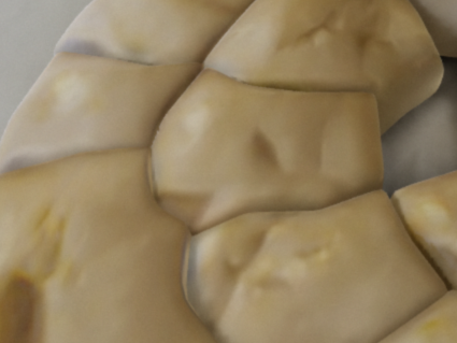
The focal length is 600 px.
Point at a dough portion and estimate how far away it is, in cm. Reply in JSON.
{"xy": [316, 52], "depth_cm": 15.7}
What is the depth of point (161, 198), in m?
0.140
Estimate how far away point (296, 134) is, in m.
0.144
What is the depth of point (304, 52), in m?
0.157
